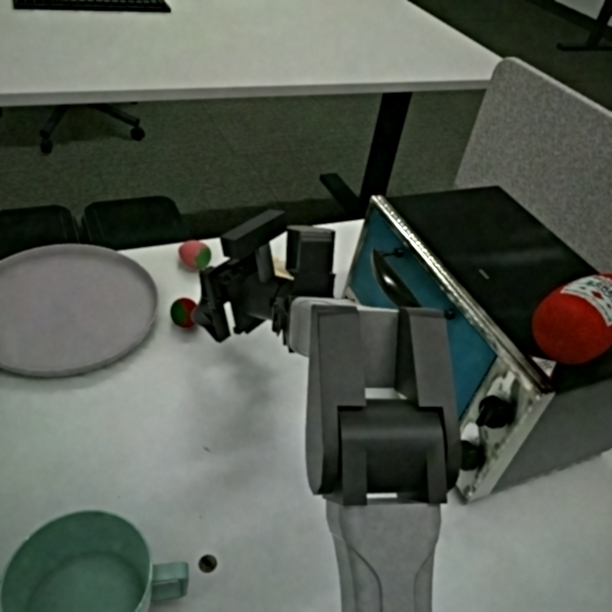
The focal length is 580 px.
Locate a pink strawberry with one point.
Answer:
(195, 258)

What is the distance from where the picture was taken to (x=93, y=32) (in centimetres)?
129.0

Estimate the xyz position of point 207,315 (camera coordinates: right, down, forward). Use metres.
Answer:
(-0.129, 0.012, 0.764)

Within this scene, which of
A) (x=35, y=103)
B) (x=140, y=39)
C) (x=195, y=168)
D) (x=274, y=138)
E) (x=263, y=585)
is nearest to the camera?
(x=263, y=585)

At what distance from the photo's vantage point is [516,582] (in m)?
0.644

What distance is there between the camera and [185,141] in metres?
2.507

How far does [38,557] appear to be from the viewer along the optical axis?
0.550 m

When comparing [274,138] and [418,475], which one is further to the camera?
[274,138]

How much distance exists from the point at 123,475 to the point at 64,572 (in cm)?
11.9

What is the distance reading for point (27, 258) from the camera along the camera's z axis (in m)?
0.910

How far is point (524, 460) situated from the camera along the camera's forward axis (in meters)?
0.678

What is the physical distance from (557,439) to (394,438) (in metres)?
0.400

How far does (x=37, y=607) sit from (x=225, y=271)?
39.8cm

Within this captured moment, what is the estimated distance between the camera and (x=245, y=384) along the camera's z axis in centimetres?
79.9

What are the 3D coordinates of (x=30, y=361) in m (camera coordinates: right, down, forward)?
(-0.366, 0.074, 0.772)

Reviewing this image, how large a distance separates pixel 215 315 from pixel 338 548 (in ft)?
1.323

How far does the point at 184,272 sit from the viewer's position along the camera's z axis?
0.958 meters

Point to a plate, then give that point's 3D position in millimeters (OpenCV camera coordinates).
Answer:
(67, 335), at (-334, 41, 816)

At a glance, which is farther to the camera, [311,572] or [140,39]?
[140,39]

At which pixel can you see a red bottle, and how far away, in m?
[559, 323], 0.566 m
